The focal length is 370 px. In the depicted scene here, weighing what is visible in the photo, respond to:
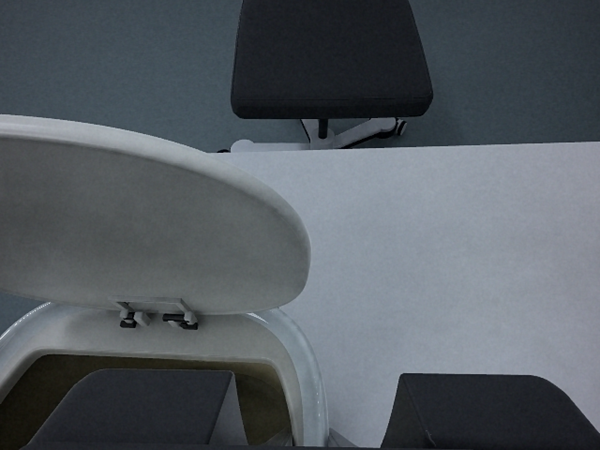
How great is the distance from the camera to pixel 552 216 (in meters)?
0.349

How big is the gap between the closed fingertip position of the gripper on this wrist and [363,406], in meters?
0.142

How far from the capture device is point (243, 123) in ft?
4.484

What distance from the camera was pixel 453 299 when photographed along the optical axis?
309 mm

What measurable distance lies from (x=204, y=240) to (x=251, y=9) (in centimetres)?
97.8

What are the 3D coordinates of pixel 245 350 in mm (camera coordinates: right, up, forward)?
(-21, -47, 141)

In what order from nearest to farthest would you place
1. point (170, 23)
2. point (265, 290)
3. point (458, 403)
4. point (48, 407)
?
point (458, 403) < point (265, 290) < point (48, 407) < point (170, 23)

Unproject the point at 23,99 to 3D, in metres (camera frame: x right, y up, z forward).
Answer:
(-1.070, 0.485, 1.442)

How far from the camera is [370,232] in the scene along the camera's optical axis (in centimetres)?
34.2

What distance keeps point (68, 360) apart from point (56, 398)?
20mm

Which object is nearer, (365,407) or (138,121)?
(365,407)

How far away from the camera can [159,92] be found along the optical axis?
4.776 ft

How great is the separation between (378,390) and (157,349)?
19.0cm

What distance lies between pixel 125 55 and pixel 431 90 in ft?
4.474

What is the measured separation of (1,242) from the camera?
0.094 m

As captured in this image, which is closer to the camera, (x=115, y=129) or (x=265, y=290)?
(x=115, y=129)

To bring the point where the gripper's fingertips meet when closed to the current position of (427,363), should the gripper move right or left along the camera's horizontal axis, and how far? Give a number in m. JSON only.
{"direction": "right", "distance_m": 0.095}

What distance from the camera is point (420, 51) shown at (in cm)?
83.0

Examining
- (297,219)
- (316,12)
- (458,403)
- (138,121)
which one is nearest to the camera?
(458,403)

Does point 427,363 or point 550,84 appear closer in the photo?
point 427,363

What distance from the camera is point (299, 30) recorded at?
33.81 inches

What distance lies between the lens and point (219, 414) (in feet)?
0.137

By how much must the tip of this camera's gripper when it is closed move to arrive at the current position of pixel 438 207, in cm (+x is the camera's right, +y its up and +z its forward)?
(12.9, 9.9, 21.1)

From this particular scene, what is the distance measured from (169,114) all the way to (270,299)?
4.665 feet

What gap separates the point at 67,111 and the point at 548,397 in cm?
170.2

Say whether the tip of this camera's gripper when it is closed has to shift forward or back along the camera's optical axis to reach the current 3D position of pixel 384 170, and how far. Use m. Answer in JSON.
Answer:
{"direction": "forward", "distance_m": 0.235}

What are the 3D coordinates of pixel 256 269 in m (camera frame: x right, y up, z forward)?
(-0.012, -0.012, 0.104)
